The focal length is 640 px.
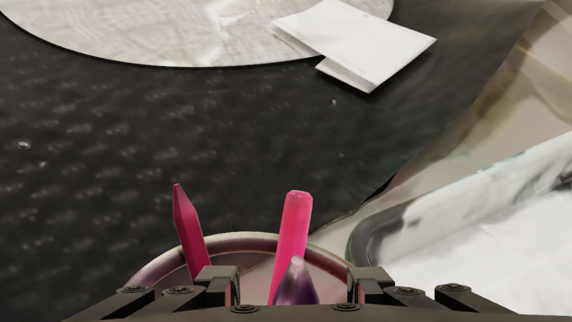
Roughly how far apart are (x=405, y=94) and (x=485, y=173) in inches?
5.20

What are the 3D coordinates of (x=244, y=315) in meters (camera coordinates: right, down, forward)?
(-0.006, 0.024, 0.100)

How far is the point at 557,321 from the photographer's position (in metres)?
0.094

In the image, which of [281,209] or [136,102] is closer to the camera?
[281,209]

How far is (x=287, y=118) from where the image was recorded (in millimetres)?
410

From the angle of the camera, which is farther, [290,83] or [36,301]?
[290,83]

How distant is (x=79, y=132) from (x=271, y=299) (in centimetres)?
20.9

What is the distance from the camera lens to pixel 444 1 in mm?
558

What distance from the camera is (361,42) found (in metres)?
0.465

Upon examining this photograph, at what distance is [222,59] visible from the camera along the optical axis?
43.8 cm

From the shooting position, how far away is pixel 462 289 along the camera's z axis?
0.425ft

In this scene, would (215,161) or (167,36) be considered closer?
(215,161)

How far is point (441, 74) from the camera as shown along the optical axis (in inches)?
17.64

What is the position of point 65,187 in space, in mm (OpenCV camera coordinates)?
(-115, 14, 333)

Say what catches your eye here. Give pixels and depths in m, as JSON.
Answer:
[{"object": "white folded paper", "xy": [354, 48], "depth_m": 0.456}, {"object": "pink pencil", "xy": [197, 262], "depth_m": 0.190}]

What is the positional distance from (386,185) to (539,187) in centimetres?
8.5

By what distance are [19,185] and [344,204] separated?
0.571ft

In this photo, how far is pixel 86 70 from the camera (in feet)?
1.337
